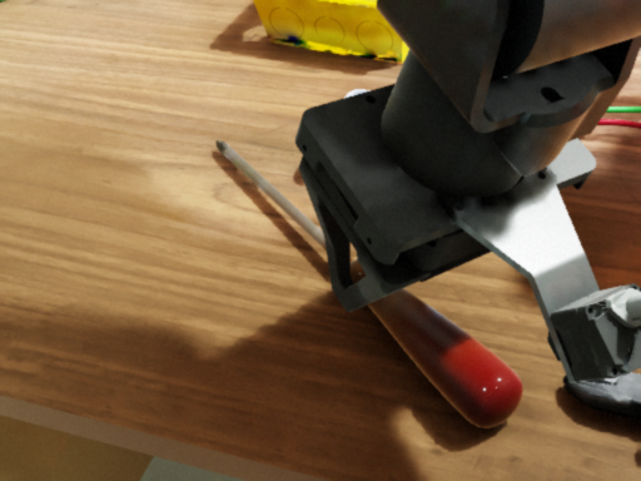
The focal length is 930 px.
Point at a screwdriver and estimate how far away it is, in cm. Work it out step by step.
Position in the image: (435, 335)
Edges: (424, 374), (466, 332)
Size in the image = sqrt((466 - 424)**2 + (374 - 332)**2) = 59 px
Physical size ~ 2.6 cm
Distance from the camera = focal length * physical size / size in the image = 930 * 2.6 / 59 = 41.0 cm
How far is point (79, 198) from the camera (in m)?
0.54
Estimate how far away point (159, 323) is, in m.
0.46
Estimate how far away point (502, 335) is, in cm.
42.8
